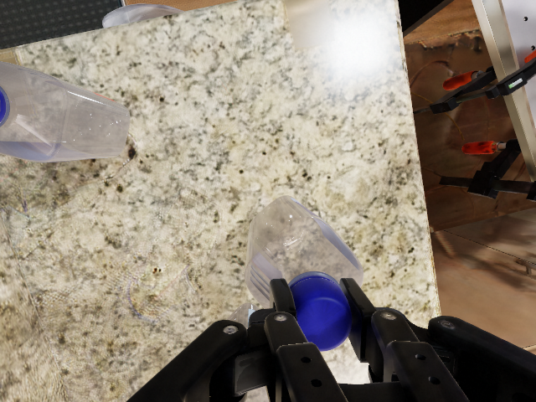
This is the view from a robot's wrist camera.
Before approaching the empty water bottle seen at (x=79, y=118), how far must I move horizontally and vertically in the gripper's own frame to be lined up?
16 cm to the left, 10 cm up.

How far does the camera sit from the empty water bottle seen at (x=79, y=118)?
24 cm.

